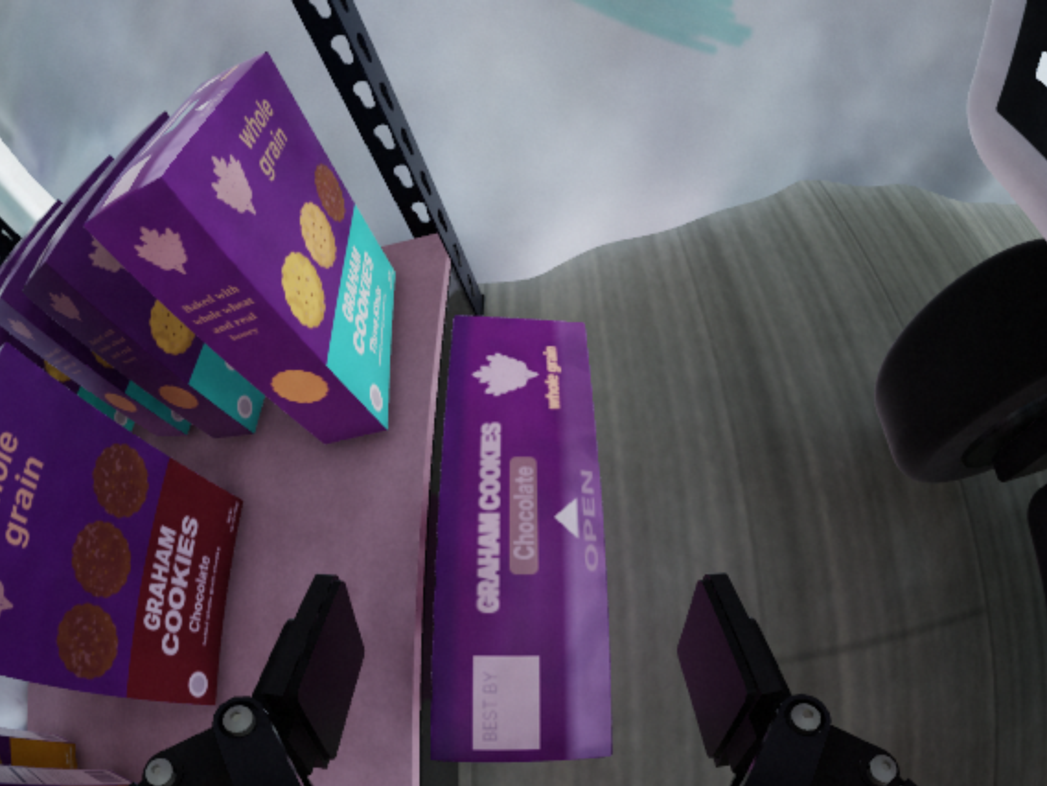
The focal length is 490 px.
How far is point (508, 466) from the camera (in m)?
0.13
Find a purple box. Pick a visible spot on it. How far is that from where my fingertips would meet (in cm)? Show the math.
Where the fingertips would meet: at (521, 587), depth ≈ 13.2 cm
Purple box: at (514, 575), depth ≈ 12.1 cm
Forward = object depth - fingertip depth = 12.1 - 13.2 = -1.1 cm
Right of the fingertips ≈ -0.2 cm
Down from the fingertips ≈ -0.7 cm
Total distance = √(forward² + right² + down²) = √((-1.1)² + (-0.2)² + (-0.7)²) = 1.3 cm
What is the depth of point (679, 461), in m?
0.33
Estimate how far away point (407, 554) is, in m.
0.25
